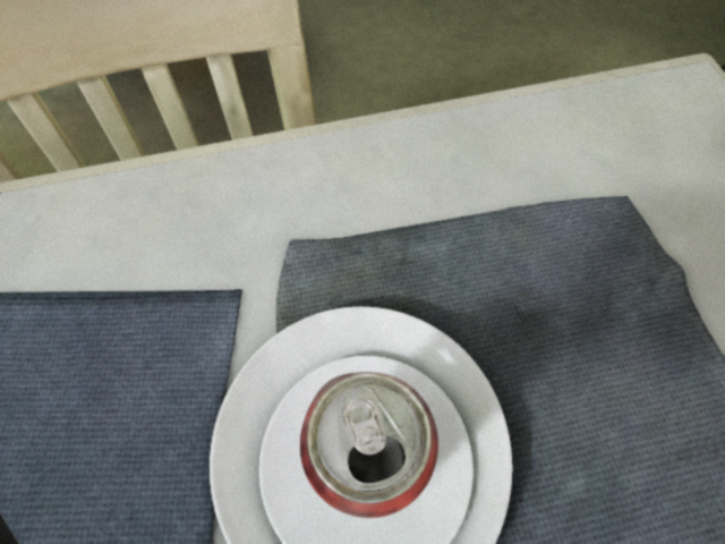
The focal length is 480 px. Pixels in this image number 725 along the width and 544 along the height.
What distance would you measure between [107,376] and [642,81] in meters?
0.577

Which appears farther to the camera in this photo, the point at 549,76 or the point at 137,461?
the point at 549,76

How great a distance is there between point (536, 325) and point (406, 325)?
0.353ft

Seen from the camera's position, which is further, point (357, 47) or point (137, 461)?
point (357, 47)

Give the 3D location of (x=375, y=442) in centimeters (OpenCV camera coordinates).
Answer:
(0.6, 7.5, 21.0)

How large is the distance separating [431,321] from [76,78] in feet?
1.297

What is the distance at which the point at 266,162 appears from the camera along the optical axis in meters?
0.445

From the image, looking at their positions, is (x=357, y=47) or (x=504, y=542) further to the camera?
(x=357, y=47)

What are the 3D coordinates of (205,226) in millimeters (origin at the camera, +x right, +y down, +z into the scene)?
(-136, -40, 413)

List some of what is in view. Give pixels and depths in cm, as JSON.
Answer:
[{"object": "drink can", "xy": [392, 432], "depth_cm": 21.4}]

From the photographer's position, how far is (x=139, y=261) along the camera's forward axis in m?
0.397

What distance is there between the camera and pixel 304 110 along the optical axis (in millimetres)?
523

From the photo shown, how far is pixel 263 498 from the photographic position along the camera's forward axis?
0.300m

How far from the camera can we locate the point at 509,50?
1607mm

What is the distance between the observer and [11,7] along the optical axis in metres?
0.391

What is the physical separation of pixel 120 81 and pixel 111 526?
5.124ft

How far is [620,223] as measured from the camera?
0.417m

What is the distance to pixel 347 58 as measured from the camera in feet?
5.182
